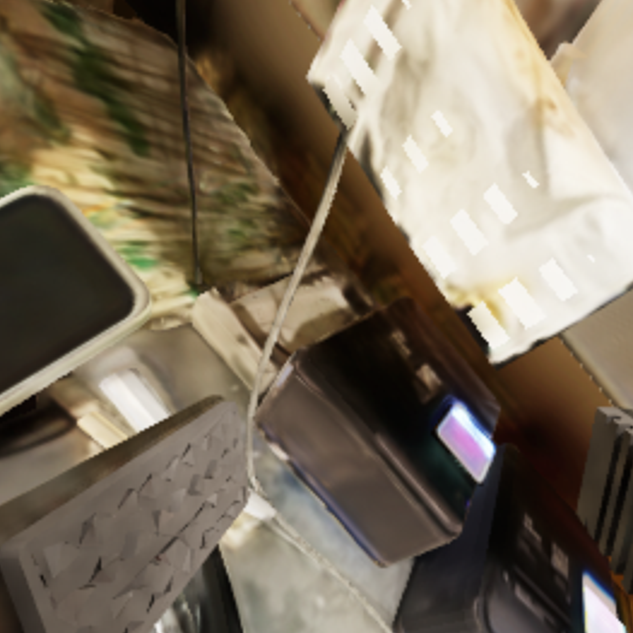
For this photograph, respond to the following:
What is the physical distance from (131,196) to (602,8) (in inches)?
13.58

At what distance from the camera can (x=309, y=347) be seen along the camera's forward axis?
26.4 cm

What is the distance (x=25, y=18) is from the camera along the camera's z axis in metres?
0.379

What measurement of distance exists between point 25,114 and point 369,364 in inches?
11.85

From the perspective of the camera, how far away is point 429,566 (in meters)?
0.252

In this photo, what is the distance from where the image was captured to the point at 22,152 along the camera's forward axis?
362mm

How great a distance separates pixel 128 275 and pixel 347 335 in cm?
13.9

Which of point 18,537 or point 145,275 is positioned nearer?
point 18,537

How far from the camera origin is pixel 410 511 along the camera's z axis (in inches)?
8.76

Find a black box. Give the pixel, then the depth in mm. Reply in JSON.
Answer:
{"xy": [412, 436], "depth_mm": 247}

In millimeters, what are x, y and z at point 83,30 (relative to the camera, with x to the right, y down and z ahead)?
(-154, -206, 404)

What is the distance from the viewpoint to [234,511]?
0.221 feet

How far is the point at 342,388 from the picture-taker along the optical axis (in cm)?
25.1

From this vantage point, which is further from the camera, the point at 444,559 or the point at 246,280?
the point at 246,280

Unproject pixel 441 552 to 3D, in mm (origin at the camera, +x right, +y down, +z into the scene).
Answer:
(110, 207, 253)

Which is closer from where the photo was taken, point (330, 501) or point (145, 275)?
point (330, 501)

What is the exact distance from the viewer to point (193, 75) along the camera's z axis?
45.9 cm

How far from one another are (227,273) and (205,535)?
1.084 feet
